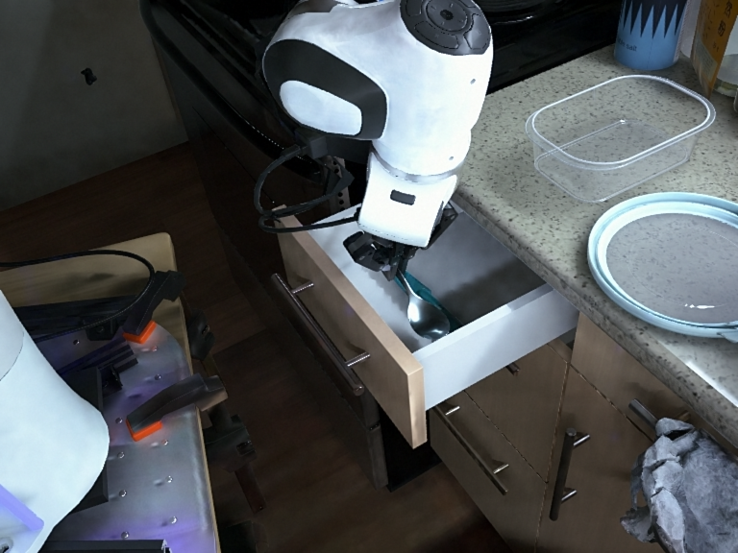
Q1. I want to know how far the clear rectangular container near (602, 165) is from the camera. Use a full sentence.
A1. In camera coordinates, the clear rectangular container near (602, 165) has a depth of 0.702 metres.

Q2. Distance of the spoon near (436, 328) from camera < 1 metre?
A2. Yes

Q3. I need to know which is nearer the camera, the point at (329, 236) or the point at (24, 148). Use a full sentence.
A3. Looking at the point at (329, 236) and the point at (24, 148), the camera sits closer to the point at (329, 236).

